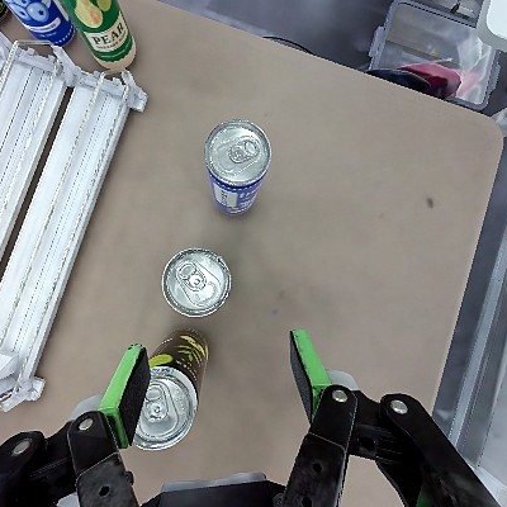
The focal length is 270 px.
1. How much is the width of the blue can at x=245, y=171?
4.7 cm.
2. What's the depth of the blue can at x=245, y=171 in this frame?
21.0 cm.
